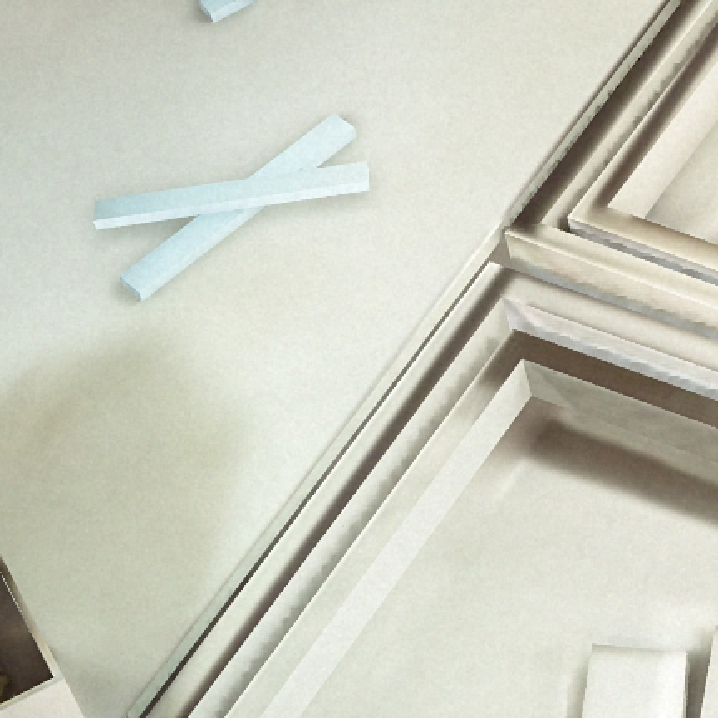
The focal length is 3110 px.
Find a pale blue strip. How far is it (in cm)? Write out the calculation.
Position in the image: (228, 195)
Opposite edges: (93, 215), (368, 175)
Apparent span = √((368 − 93)² + (215 − 175)²) = 278 px
Physical span ≈ 12.1 cm
Depth = focal length × physical span / apparent span = 3110 × 12.1 / 278 = 135.4 cm
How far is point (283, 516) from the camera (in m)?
1.236
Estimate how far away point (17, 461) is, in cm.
127.1
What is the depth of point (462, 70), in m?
1.378
